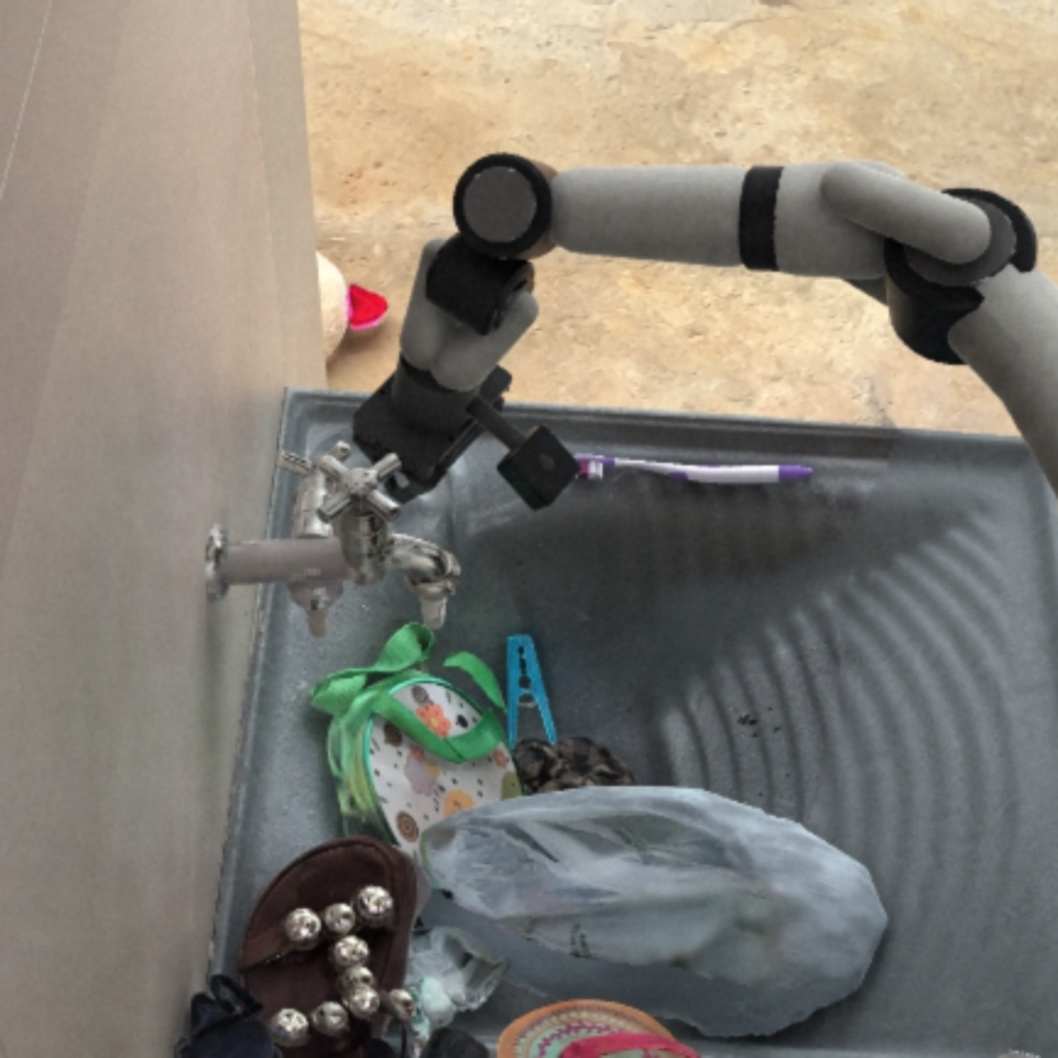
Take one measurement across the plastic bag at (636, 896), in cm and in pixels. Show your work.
Real size: about 30.8 cm
Opposite edges: (419, 846), (874, 951)
Size in pixels = sqrt((874 - 419)^2 + (951 - 846)^2) = 467 px
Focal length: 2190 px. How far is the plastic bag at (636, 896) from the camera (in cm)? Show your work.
Depth = focal length * real size / size in pixels = 2190 * 30.8 / 467 = 144.4 cm
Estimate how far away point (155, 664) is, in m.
1.13
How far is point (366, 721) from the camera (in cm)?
149.6
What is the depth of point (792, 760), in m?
1.59
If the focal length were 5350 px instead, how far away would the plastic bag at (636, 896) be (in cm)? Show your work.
Depth = focal length * real size / size in pixels = 5350 * 30.8 / 467 = 352.8 cm
